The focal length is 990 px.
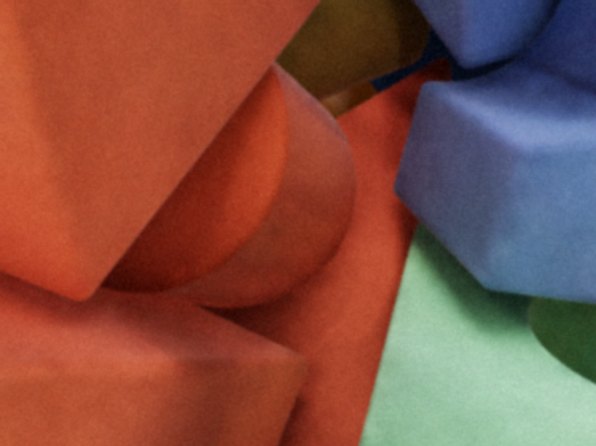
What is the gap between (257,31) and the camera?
0.112 m

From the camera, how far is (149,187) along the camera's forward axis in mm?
101

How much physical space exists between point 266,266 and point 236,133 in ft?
0.068

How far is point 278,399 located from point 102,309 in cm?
3.0

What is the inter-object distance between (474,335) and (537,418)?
0.70 inches

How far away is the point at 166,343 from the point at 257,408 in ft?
0.071

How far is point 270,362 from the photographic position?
12.5 centimetres

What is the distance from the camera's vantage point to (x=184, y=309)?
0.136 m

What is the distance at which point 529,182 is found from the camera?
116mm

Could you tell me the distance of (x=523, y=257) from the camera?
119 millimetres

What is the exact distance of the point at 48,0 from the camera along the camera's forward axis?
0.245 feet

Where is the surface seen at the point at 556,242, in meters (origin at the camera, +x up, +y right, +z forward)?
(-0.002, 0.032, 0.119)

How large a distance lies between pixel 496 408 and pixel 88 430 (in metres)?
0.046

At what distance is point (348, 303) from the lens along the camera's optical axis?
0.150 metres

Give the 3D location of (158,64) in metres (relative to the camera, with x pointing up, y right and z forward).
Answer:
(0.015, -0.013, 0.094)

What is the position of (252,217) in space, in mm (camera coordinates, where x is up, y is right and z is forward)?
(1, -5, 120)

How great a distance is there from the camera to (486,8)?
14.3cm
